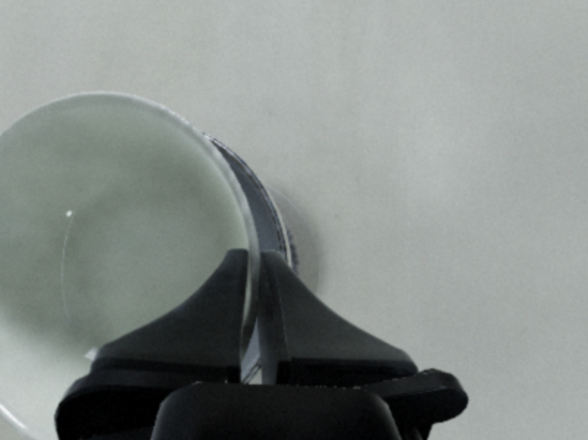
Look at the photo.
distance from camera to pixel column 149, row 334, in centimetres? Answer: The camera is 6.3 cm from pixel column 149, row 334.
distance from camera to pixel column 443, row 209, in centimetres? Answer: The camera is 27.4 cm from pixel column 443, row 209.
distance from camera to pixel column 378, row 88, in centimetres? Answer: The camera is 29.0 cm from pixel column 378, row 88.
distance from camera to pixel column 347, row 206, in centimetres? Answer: The camera is 28.3 cm from pixel column 347, row 206.
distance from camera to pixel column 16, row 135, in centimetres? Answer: The camera is 13.4 cm from pixel column 16, row 135.
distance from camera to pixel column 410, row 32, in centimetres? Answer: The camera is 29.1 cm from pixel column 410, row 32.
